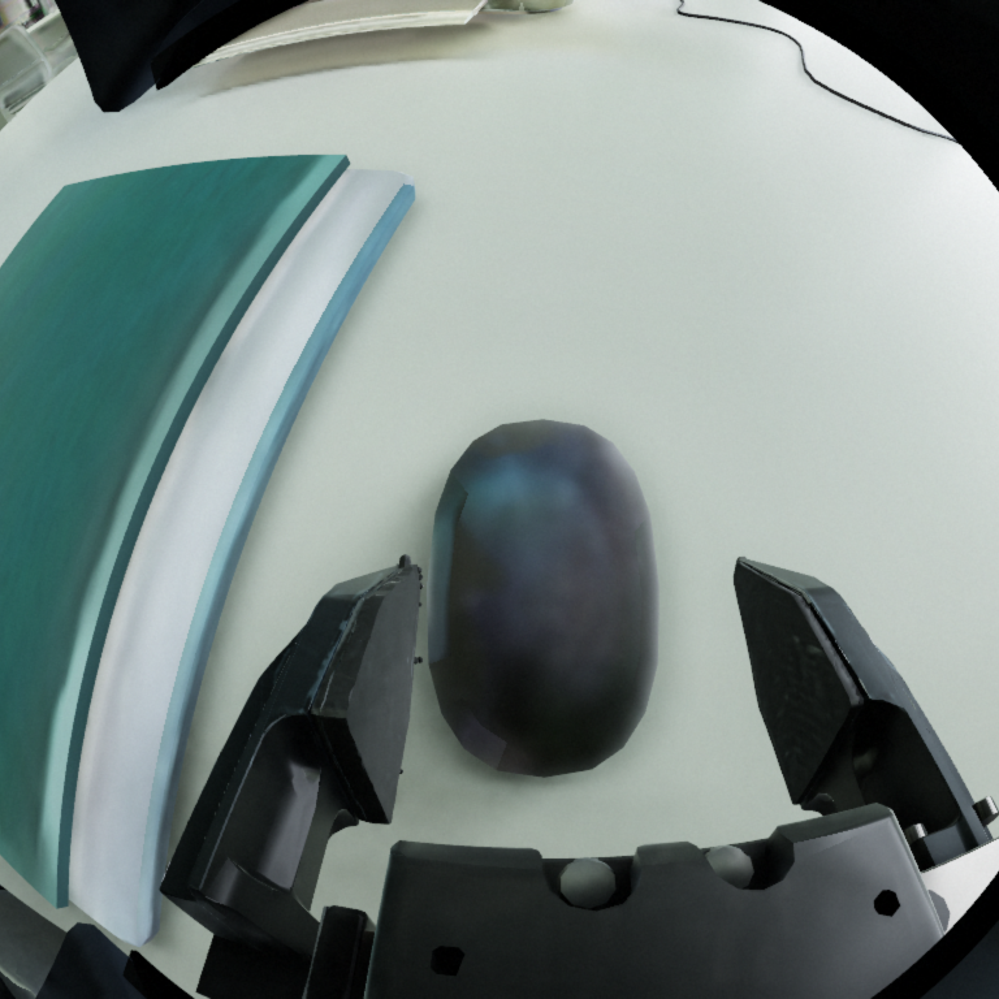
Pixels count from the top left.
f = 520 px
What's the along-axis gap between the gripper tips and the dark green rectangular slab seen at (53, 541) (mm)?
Roughly 20 millimeters.
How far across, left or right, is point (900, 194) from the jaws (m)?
Looks like 0.234 meters right.
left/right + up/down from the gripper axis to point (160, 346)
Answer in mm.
Move the gripper 153 millimeters left and 43 millimeters up.
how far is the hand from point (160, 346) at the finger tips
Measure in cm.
About 17.6 centimeters straight-line.
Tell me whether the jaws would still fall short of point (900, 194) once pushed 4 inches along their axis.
yes
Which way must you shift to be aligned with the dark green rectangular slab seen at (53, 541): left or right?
Left, that's it.
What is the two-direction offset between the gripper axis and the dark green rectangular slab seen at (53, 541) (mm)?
Move 183 millimeters left and 11 millimeters down.
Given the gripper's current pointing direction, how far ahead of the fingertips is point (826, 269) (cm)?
It's 14.6 centimeters.
